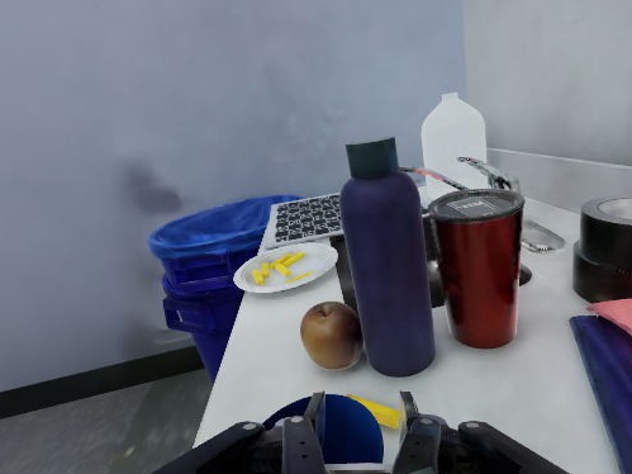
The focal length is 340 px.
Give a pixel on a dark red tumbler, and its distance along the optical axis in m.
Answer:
[488, 247], 0.274 m

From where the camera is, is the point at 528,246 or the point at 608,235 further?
the point at 528,246

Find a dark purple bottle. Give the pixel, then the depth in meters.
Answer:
(391,290), 0.287 meters

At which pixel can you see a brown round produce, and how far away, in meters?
[327, 341], 0.332 meters

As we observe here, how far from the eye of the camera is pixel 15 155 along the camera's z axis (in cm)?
155.1

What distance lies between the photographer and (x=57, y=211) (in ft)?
5.329

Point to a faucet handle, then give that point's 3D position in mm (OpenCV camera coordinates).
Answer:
(500,178), at (323, -100, 526)

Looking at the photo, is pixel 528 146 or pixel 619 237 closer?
pixel 619 237

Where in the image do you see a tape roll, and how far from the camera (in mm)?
[621,219], 292 mm

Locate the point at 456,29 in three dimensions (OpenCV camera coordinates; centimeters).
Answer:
(64.9, -92.3, 139.1)

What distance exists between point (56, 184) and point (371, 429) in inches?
70.16

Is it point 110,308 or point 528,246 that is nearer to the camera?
point 528,246

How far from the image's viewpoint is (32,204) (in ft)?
5.296

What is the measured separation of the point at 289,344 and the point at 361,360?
0.099 metres

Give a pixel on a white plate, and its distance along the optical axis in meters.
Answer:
(316,254), 0.651 meters

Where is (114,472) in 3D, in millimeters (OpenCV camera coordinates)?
(-713, 877, 1437)

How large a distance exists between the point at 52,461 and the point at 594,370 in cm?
197.9

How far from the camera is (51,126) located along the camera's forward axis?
1.516 meters

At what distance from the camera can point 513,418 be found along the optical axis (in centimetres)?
24.8

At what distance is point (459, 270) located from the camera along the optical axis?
0.297 m

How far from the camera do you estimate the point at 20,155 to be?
1551mm

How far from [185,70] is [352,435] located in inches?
61.34

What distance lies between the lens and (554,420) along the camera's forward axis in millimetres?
236
